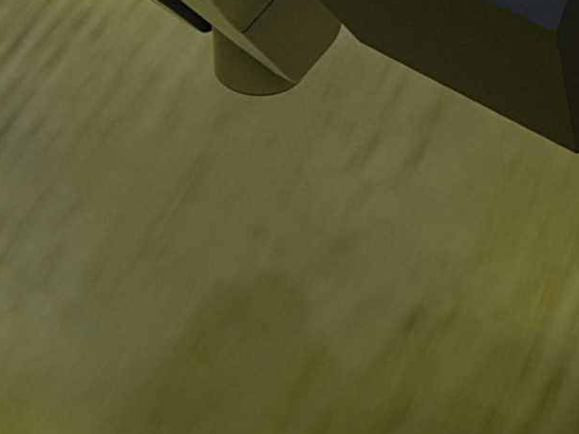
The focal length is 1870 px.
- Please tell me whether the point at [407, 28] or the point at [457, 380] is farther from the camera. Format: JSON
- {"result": "point at [457, 380]"}
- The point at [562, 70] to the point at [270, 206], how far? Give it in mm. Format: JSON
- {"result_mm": 142}
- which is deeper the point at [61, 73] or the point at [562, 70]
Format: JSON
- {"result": "point at [61, 73]"}
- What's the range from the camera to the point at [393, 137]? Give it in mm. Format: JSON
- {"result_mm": 312}
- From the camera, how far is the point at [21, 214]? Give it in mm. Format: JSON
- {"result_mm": 298}
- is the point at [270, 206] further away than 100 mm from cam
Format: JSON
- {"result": true}
